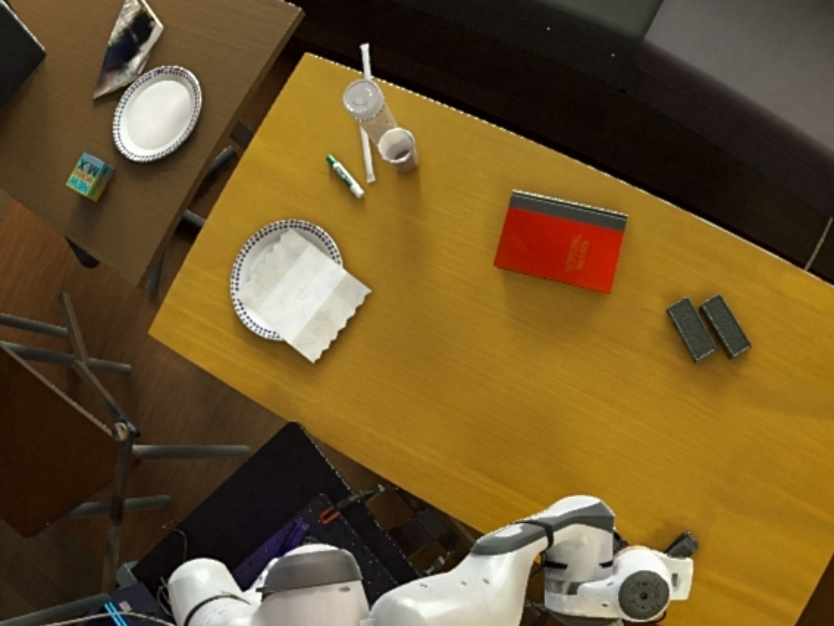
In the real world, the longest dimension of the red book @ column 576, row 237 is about 0.2 m.
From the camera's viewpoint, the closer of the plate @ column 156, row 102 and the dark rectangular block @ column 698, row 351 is the dark rectangular block.
